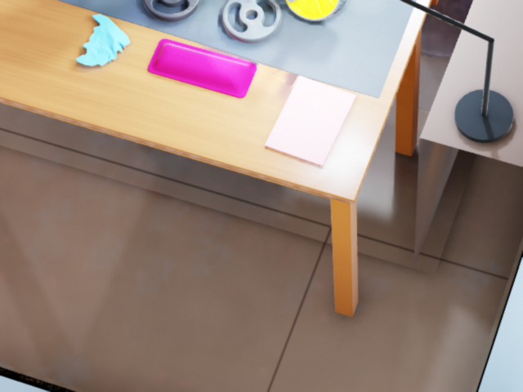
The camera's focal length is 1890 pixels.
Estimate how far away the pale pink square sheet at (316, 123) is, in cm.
464.8
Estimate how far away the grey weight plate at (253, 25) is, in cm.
469.2
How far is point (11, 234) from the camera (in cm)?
523.8
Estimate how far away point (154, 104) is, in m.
4.546
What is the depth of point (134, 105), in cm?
454.7
